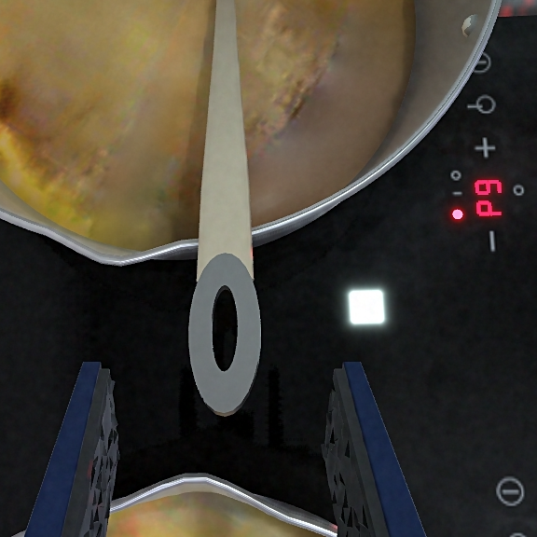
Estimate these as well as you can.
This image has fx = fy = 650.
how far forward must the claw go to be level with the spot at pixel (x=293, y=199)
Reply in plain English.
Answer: Approximately 13.5 cm.
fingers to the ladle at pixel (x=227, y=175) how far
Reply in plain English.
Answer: I'd put it at 8.4 cm.
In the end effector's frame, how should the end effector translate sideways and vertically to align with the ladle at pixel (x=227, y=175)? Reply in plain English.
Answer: Move 0.3 cm right and 2.1 cm up.
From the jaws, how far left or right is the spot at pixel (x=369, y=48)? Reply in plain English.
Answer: 6.5 cm right, approximately.
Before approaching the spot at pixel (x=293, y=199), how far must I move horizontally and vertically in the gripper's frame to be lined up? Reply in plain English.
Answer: Go 3.1 cm right and 1.3 cm down.
